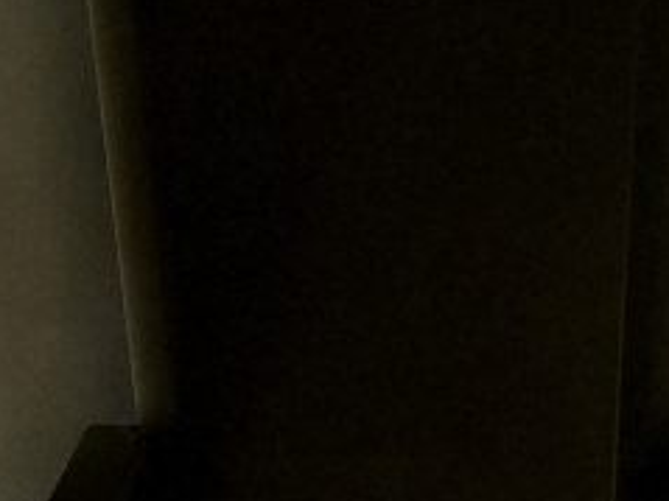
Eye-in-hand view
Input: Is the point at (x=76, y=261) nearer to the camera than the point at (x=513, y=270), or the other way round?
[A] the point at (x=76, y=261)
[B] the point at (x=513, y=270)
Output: B
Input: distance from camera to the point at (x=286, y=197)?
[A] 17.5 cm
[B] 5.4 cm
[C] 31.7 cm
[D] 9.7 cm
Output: D
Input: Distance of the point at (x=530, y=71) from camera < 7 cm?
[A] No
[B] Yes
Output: A
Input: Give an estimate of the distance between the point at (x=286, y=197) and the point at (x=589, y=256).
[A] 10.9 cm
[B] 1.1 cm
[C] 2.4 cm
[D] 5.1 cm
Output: C
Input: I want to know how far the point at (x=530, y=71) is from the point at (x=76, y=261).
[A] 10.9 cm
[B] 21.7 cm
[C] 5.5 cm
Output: C
